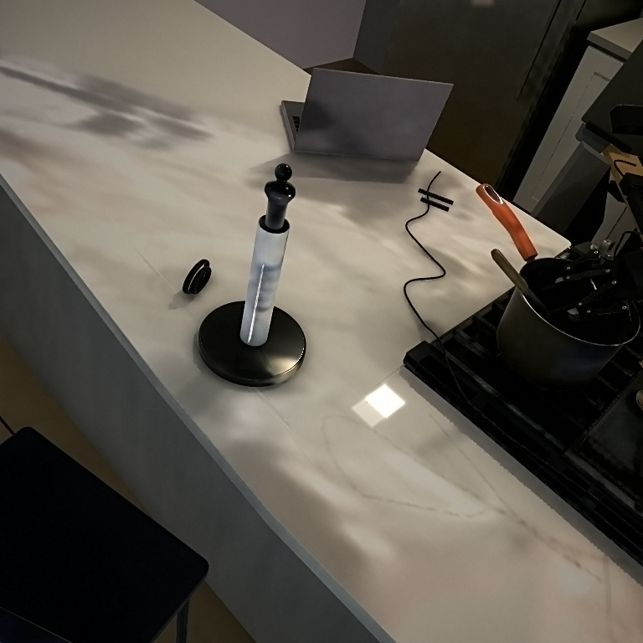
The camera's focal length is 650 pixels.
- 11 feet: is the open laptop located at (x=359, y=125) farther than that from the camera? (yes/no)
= No
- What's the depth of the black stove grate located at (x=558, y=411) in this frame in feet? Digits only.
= 3
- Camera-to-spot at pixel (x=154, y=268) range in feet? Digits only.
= 4
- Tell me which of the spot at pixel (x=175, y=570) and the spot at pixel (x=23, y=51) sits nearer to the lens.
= spot at pixel (x=175, y=570)
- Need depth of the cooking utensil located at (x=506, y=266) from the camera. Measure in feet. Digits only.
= 3
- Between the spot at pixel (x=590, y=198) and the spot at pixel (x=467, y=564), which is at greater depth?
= spot at pixel (x=590, y=198)
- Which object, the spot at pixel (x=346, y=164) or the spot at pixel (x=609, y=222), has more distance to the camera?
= spot at pixel (x=609, y=222)
